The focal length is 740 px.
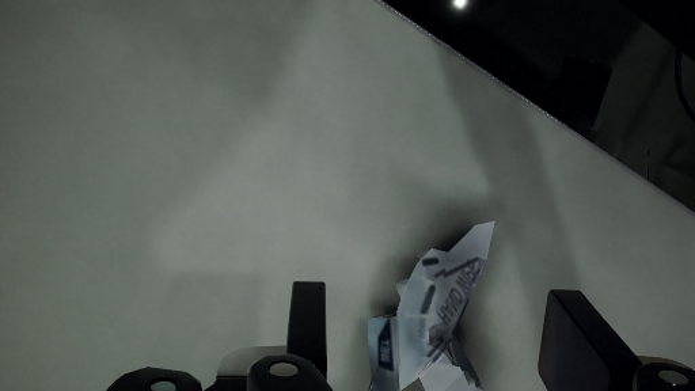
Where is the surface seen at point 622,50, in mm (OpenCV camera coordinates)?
(395, -208, 1067)

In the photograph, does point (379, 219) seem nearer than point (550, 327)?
No

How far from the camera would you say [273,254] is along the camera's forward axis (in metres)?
0.200

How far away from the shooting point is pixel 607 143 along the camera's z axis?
1.083 m

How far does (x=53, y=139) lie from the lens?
7.56 inches

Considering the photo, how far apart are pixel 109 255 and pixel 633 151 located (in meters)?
1.015

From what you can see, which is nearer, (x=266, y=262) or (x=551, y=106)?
(x=266, y=262)

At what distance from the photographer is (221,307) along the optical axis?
7.90 inches

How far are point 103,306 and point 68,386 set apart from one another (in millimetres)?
24

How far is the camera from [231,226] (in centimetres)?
19.8

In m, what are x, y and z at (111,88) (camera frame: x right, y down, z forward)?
(-0.061, -0.027, 0.191)

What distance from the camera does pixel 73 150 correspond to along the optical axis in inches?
7.59

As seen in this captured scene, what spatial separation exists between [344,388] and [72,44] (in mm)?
116

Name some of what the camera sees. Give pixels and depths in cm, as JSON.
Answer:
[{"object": "small crumpled wrapper", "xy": [411, 334], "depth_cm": 18.9}]

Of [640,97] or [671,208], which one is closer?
[671,208]

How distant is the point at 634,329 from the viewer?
0.209m

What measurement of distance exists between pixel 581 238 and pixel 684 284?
0.109 ft

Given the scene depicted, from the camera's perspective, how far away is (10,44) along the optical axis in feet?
0.618
